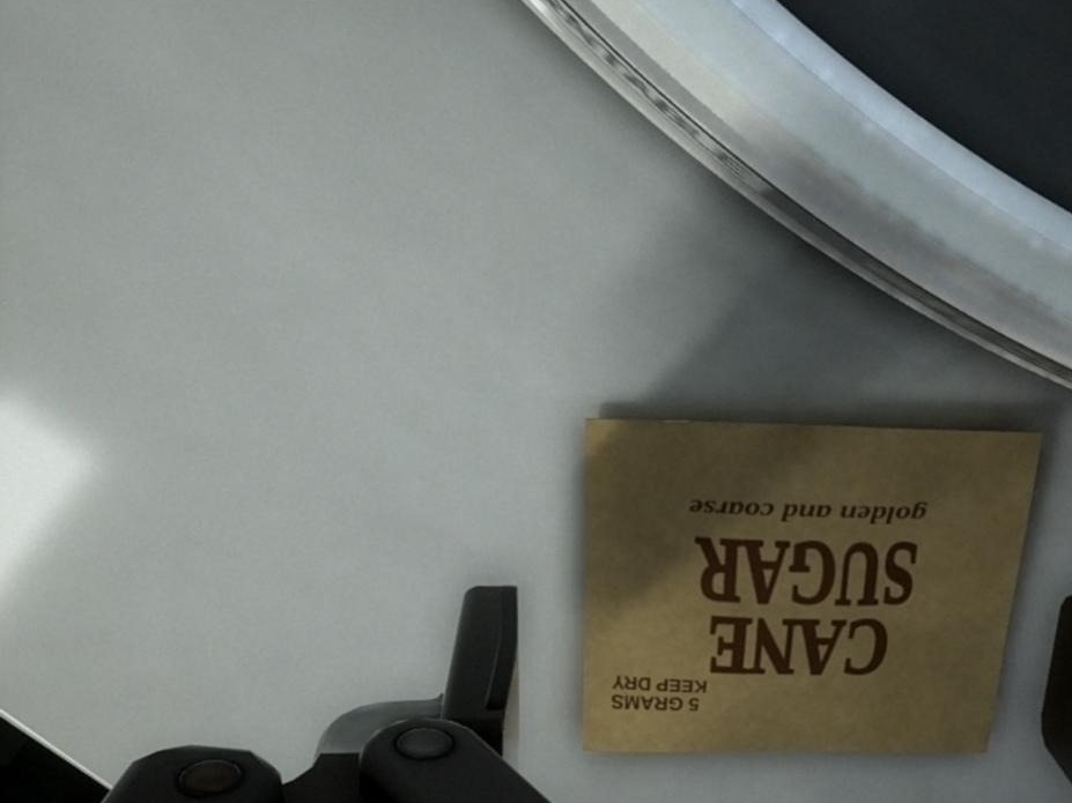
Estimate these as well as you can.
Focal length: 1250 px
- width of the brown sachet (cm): 6.0
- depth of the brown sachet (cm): 17.3
